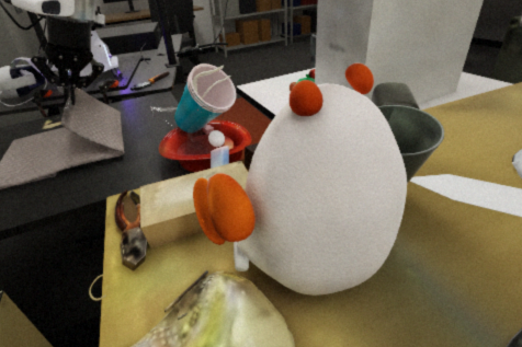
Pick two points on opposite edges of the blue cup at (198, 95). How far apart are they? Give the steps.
True span ~ 11.5 cm
Edge pixels: (177, 105), (231, 80)
Span in pixels = sqrt((231 - 177)**2 + (105 - 80)**2) = 60 px
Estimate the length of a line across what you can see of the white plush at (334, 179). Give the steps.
True span ~ 20.1 cm
Edge pixels: (239, 271), (389, 126)
Span in pixels = sqrt((389 - 239)**2 + (271 - 126)**2) = 209 px
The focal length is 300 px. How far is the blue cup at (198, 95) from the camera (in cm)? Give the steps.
Depth = focal length * true span / span in pixels = 300 * 11.5 / 60 = 57.5 cm
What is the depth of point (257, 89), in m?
1.177
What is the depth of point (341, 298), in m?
0.309
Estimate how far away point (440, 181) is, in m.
0.453
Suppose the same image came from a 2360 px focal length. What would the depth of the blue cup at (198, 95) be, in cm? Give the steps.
Depth = focal length * true span / span in pixels = 2360 * 11.5 / 60 = 452.3 cm
